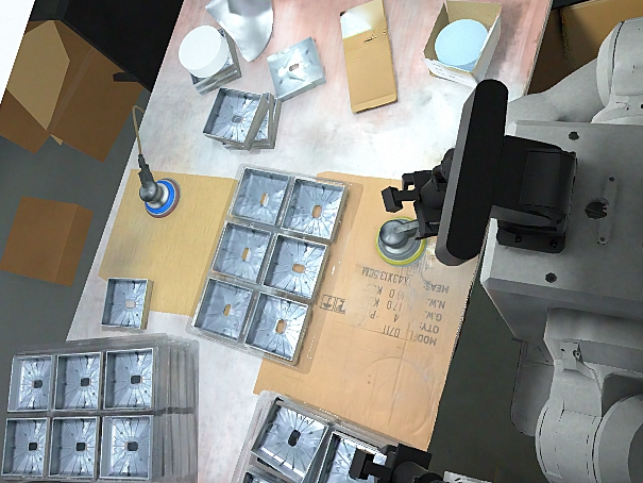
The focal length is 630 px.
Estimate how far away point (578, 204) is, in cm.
61.7
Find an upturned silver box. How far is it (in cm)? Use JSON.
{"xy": [285, 88], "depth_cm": 165.5}
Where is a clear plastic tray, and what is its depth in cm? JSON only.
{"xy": [193, 359], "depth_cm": 157.8}
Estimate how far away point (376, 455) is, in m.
1.258
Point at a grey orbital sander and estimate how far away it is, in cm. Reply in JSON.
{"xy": [400, 249], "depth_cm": 140.3}
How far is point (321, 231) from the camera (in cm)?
151.8
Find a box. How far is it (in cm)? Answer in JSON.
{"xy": [217, 305], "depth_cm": 159.1}
